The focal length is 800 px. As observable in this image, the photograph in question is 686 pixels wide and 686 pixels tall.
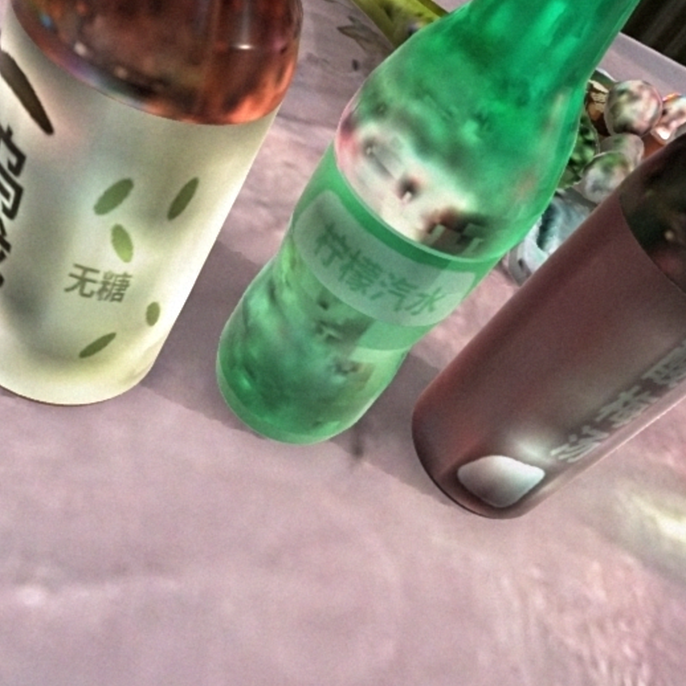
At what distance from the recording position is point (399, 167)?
203 mm

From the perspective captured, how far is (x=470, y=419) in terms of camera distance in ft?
0.952

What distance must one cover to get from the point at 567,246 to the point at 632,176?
31 millimetres

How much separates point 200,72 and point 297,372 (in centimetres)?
11.4

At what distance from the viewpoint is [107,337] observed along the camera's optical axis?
234mm

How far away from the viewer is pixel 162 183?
0.624 feet

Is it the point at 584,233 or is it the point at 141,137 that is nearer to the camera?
the point at 141,137

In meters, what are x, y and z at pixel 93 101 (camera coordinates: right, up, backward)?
(-0.054, 0.052, -0.172)

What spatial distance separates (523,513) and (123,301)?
0.586 feet

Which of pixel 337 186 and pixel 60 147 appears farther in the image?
pixel 337 186

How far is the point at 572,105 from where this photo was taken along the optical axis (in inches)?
7.82

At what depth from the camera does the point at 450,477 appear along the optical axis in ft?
1.000

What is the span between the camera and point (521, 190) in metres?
0.204

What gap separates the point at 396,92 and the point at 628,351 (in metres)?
0.107

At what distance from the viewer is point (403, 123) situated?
0.200 meters

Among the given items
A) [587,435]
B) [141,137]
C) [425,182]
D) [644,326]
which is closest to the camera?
[141,137]

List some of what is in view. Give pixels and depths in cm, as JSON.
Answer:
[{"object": "tea bottle", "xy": [137, 92], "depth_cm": 16.9}, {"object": "brown bottle", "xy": [540, 384], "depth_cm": 26.5}, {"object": "green soda bottle", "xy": [423, 171], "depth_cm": 20.0}]

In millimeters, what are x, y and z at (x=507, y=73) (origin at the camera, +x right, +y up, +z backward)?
(39, 64, -189)
